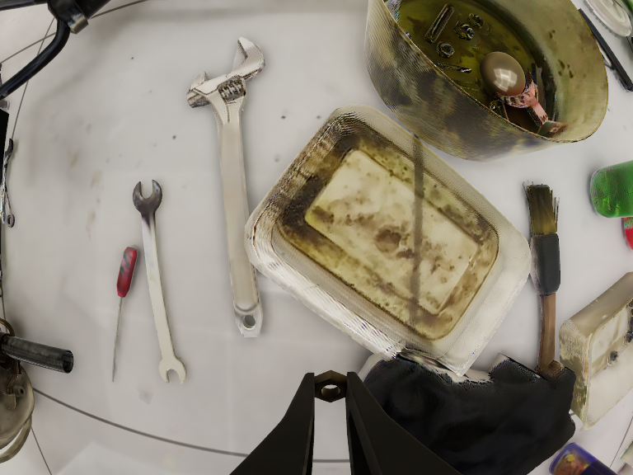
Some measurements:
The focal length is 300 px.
Estimate how far from the lens the silver adjustable wrench seen at (231, 105) is. Answer in centimetres. Digits only.
19

Estimate the depth separation of the shiny grey-brown dome seen at (507, 91) relative to the dark metal nut seen at (320, 394). Answer in centimetres. Digits only.
7

farther from camera: pixel (382, 470) or the paint brush seen at (542, 231)?
paint brush seen at (542, 231)

what is distance of pixel (438, 147) to the camera
Answer in centimetres. Digits only.
19

What's the range from the camera to the greasy plastic tray seen at (444, 244) (centimetres)? Digits only.
19

How far from the camera would you say pixel (236, 165) is (centimetres)? Digits only.
19

Range to pixel (319, 141) (centimetres)? Digits only.
18

What is the depth value of pixel (297, 160) (centimetres)? Digits only.
17

